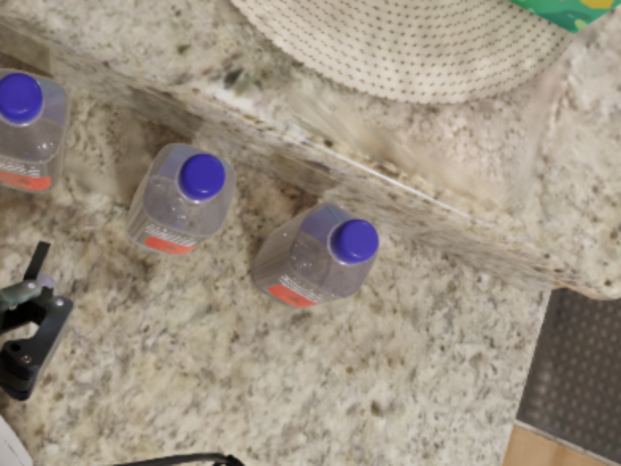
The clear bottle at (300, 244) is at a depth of 581 millimetres.
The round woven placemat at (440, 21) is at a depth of 662 millimetres.
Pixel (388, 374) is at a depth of 732 millimetres.
